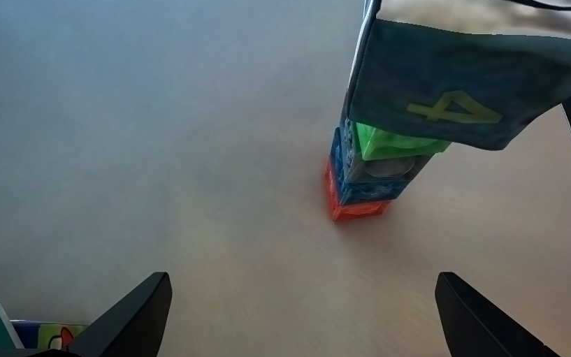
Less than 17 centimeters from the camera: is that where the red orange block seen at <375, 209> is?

No.

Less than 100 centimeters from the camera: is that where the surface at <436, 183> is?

Yes.

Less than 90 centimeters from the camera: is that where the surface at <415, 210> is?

Yes.

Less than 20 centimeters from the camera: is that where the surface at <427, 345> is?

No.

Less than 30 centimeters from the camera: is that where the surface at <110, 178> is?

No.

